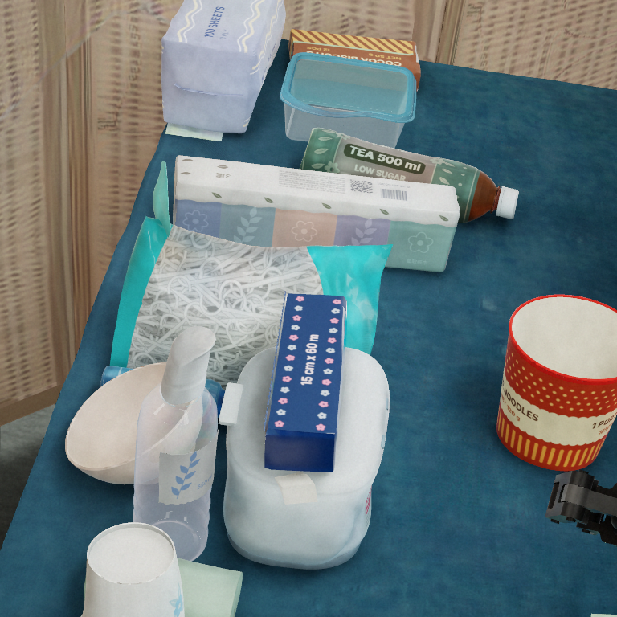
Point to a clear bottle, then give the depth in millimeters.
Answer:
[162, 460], 966 millimeters

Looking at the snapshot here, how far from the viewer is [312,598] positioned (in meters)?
1.03

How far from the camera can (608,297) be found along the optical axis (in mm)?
1370

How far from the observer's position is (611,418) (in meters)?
1.14

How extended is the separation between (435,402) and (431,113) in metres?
0.51

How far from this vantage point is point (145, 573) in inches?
34.69

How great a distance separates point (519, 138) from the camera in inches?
62.86

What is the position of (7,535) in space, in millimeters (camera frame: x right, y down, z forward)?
(-225, 170, 1051)

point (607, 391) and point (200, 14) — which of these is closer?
point (607, 391)

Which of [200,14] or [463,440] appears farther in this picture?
[200,14]

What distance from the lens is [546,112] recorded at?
5.422 feet

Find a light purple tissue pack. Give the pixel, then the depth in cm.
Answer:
(208, 63), 148.7 cm

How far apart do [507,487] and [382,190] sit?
0.34 m

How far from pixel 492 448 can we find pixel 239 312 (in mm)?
243

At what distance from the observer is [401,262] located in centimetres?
136.2

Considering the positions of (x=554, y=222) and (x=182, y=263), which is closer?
(x=182, y=263)

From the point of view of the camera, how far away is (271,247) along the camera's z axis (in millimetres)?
1183

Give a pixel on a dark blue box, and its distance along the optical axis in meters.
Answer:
(318, 343), 1.019 meters

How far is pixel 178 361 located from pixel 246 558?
199 mm

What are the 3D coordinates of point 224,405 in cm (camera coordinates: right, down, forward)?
(-6.1, 7.1, 102.7)

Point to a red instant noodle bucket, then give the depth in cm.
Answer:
[561,337], 119.3 cm
